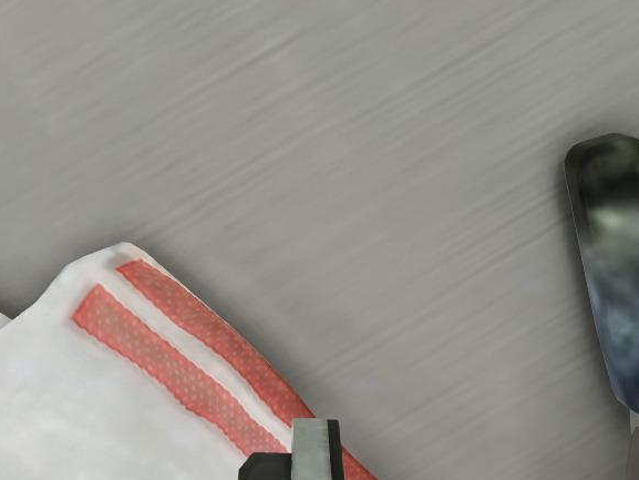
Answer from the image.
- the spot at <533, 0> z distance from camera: 0.290 metres
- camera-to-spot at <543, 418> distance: 0.318 metres
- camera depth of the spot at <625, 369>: 0.303 metres
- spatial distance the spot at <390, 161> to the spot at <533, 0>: 0.053 metres
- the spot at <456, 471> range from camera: 0.317 metres
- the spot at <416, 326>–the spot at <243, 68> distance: 0.081 metres
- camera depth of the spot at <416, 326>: 0.305 metres
